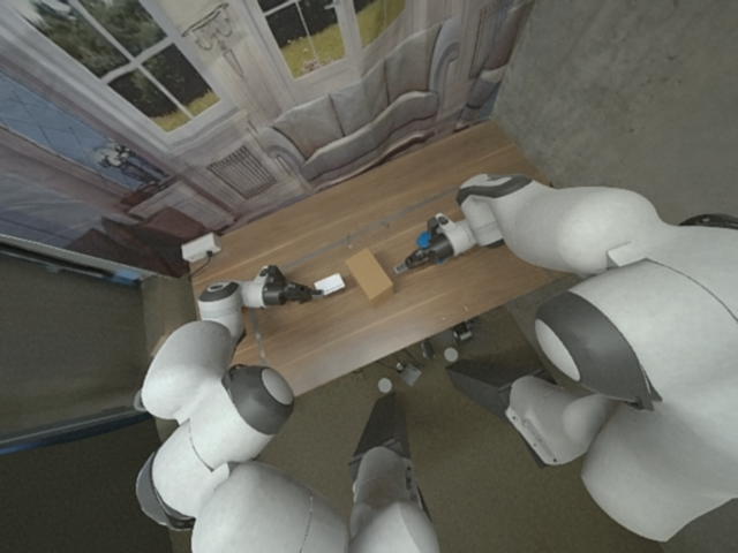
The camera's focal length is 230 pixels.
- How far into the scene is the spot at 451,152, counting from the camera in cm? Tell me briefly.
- 99.9 cm, roughly.
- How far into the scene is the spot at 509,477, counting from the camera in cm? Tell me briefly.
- 131.7 cm, roughly.
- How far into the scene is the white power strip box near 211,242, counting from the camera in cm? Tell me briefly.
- 94.5 cm, roughly.
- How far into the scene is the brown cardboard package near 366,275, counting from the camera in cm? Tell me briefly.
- 71.0 cm, roughly.
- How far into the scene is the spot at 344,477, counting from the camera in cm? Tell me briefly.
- 141.0 cm, roughly.
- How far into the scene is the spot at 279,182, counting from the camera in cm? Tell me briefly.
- 89.2 cm, roughly.
